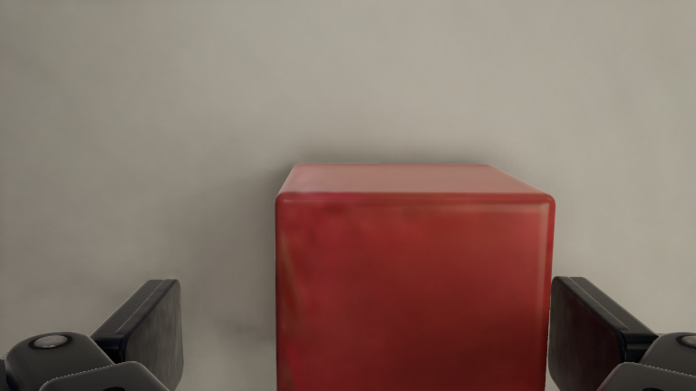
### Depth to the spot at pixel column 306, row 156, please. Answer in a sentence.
From the lens, the spot at pixel column 306, row 156 is about 16.4 cm away.

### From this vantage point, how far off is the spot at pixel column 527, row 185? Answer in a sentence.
As far as I can tell, the spot at pixel column 527, row 185 is 12.5 cm from the camera.

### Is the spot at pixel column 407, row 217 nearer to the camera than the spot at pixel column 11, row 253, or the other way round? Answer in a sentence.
Depth-wise, of the spot at pixel column 11, row 253 and the spot at pixel column 407, row 217, the nearer is the spot at pixel column 407, row 217.

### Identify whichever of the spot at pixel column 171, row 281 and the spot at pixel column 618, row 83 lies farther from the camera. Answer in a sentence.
In this photo, of the spot at pixel column 171, row 281 and the spot at pixel column 618, row 83, the more distant one is the spot at pixel column 618, row 83.

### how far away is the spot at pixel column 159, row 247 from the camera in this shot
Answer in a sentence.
The spot at pixel column 159, row 247 appears at a camera distance of 16.7 cm.

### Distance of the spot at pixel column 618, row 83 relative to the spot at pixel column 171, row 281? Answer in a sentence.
Going straight from the spot at pixel column 171, row 281 to the spot at pixel column 618, row 83 covers 11.5 cm.

